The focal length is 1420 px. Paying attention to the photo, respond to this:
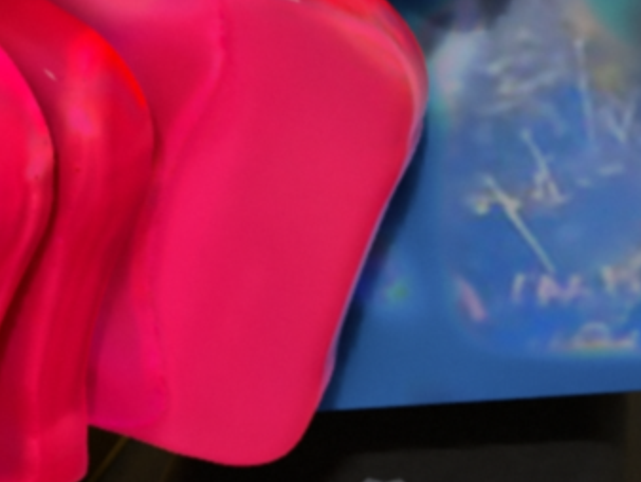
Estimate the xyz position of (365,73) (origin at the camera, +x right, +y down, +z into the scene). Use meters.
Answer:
(0.008, -0.029, 0.251)

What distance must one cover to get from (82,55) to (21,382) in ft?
0.224

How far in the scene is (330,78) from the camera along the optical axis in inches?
9.97

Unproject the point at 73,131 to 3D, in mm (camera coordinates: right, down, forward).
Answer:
(-42, -19, 245)

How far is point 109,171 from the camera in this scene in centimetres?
25.0

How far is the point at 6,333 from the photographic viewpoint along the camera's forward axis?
10.77 inches

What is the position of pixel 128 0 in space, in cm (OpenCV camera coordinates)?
(-3.4, -4.2, 25.5)

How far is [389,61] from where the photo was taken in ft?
0.823

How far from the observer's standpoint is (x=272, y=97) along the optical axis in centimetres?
25.8

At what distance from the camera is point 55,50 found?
0.246m

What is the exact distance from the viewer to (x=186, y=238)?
0.276 m

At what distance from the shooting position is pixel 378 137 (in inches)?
10.13

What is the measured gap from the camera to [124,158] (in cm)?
25.2

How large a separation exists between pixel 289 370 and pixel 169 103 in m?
0.060
